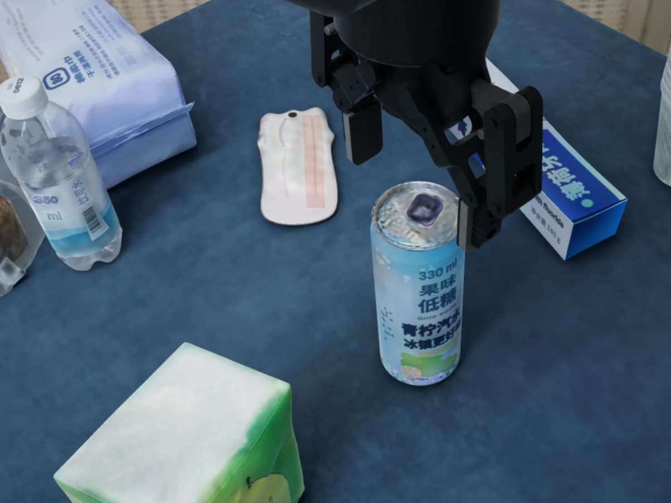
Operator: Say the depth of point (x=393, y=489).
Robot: ~20.2 in
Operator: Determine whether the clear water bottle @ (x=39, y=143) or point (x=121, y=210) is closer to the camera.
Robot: the clear water bottle @ (x=39, y=143)
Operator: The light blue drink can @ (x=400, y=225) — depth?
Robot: ~18.4 in
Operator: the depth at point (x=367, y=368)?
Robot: ~22.6 in
